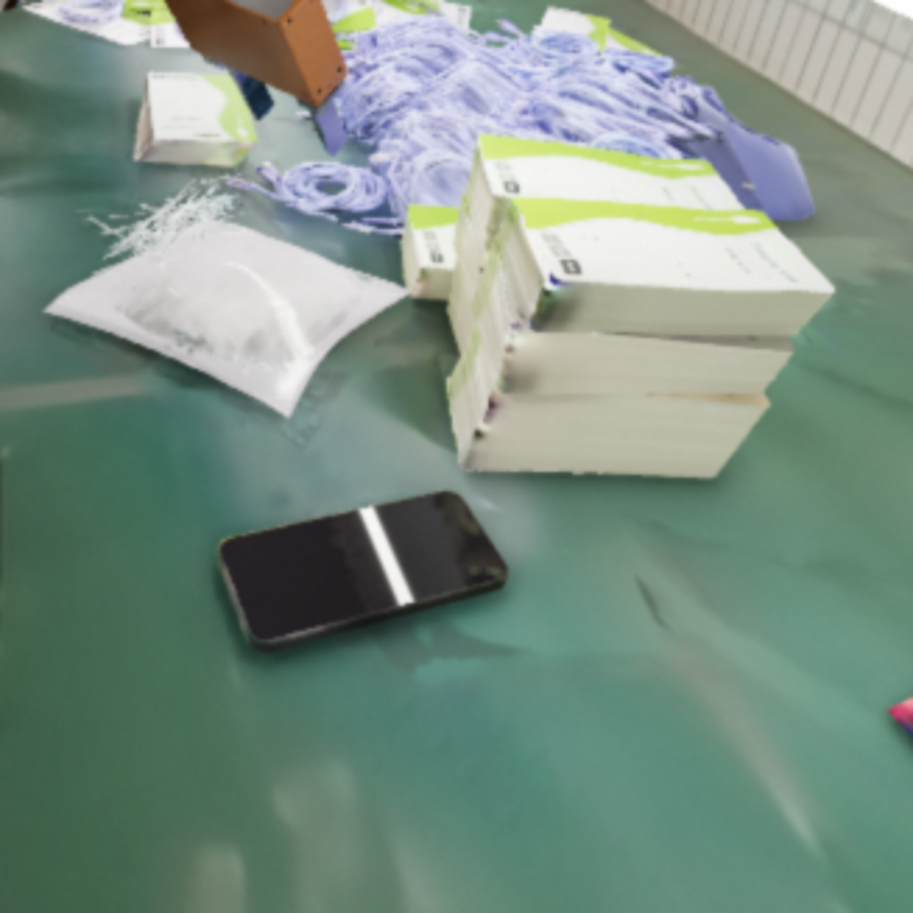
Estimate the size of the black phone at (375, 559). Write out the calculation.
Real size ≈ 15.7 cm
Edges: (232, 599), (485, 530)
Size in pixels = √((485 − 232)² + (599 − 530)²) = 262 px
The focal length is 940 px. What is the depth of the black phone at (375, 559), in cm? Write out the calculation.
Distance from the camera = focal length × real size ÷ size in pixels = 940 × 15.7 ÷ 262 = 56.3 cm
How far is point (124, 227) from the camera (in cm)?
82.5
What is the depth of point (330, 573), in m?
0.531
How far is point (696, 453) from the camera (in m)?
0.640
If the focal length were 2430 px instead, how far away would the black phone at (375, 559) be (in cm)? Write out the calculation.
Distance from the camera = focal length × real size ÷ size in pixels = 2430 × 15.7 ÷ 262 = 145.6 cm
